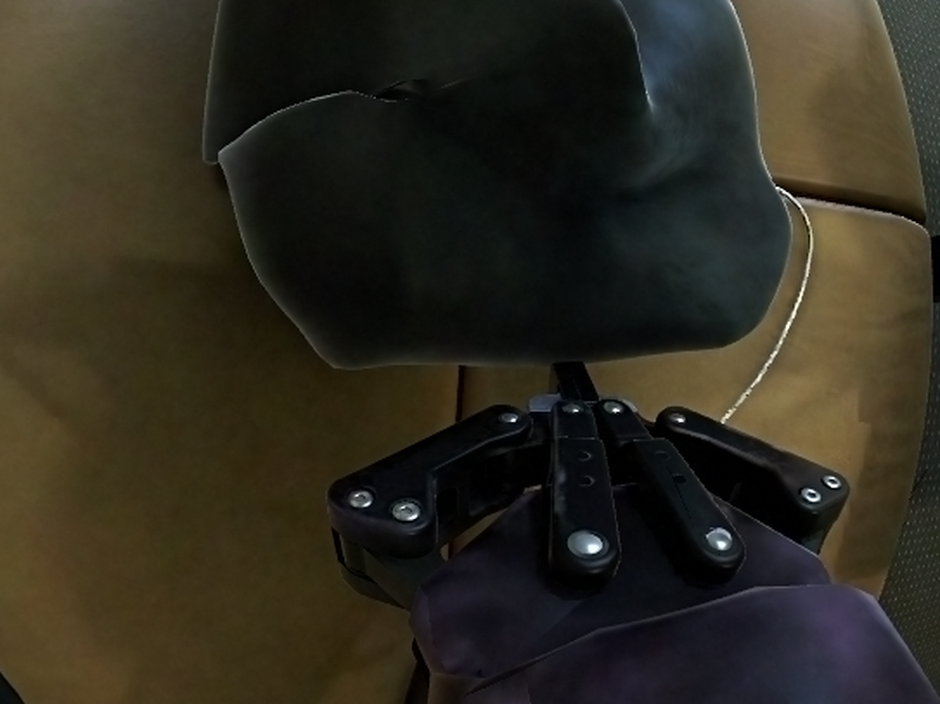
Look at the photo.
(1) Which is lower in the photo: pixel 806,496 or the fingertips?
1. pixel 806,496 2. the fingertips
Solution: 1
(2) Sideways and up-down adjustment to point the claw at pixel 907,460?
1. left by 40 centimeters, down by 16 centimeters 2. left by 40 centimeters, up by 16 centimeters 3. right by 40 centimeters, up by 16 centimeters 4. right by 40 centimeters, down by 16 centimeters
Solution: 4
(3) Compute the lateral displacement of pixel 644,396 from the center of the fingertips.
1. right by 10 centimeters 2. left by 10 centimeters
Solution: 1
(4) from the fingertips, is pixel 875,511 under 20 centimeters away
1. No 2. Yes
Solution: 1
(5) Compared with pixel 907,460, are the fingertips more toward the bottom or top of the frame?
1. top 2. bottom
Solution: 1
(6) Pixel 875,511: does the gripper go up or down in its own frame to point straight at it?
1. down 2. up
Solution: 1
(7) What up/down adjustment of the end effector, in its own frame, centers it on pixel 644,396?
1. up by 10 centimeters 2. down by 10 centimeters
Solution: 2
